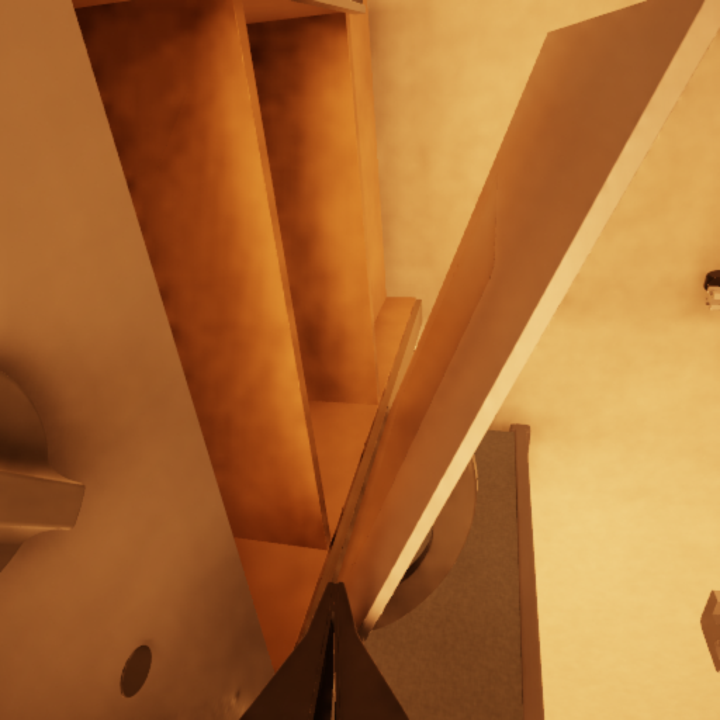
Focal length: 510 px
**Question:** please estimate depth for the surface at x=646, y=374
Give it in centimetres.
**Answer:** 69.7 centimeters

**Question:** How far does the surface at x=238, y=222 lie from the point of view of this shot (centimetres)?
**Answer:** 24.6 centimeters

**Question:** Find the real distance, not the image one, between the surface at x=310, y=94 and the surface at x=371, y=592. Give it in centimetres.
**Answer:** 33.9 centimeters

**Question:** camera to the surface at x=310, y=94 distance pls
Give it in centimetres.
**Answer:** 37.3 centimeters

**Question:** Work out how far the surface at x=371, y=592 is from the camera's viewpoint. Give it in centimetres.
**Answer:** 16.8 centimeters

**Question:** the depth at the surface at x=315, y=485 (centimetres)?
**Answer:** 32.6 centimeters

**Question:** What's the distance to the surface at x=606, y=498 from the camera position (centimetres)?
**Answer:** 81.7 centimeters

